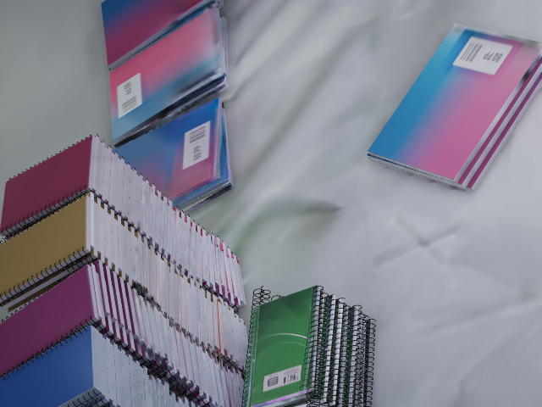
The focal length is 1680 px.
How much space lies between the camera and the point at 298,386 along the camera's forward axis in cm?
175.7

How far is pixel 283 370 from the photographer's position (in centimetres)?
178.4

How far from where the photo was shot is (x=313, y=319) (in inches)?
70.78

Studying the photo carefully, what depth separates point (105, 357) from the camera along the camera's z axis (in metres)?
1.666

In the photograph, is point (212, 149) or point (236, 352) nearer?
point (236, 352)

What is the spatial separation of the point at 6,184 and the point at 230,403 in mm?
365

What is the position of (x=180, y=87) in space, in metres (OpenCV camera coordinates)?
(-0.125, -0.161, 2.340)

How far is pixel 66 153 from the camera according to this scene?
190.1cm

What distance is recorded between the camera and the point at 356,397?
5.891ft

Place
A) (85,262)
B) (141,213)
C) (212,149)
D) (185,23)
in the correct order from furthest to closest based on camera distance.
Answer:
(185,23) → (212,149) → (141,213) → (85,262)

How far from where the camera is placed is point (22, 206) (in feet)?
6.214

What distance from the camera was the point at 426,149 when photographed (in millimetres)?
1954

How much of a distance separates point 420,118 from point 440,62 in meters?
0.082

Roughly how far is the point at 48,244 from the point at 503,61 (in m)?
0.571

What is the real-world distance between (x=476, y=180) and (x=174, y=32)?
26.92 inches

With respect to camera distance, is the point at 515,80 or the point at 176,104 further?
the point at 176,104

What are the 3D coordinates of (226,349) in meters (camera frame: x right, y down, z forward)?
(-0.051, 0.167, 1.922)
